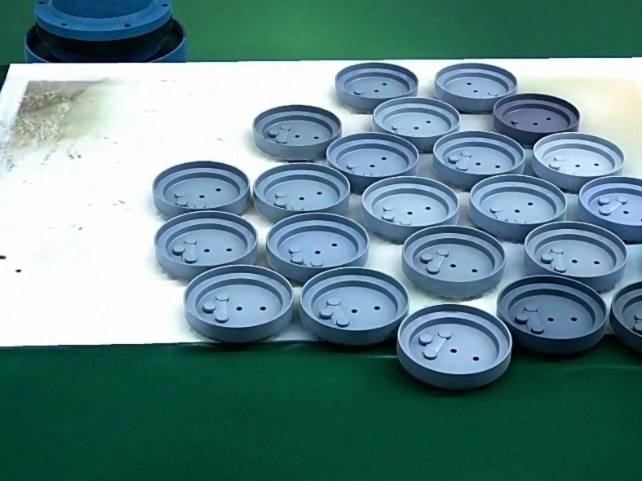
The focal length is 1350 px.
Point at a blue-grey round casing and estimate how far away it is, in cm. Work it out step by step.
Location: (546, 245)
Opposite edges: (524, 240), (626, 265)
Apparent size = sqrt((626 - 524)^2 + (265 - 240)^2) = 105 px
Actual size ≈ 6.5 cm
Distance = focal length * actual size / apparent size = 1350 * 6.5 / 105 = 83.6 cm
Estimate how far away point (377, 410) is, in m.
0.722
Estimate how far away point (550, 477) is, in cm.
68.1
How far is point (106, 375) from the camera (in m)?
0.741
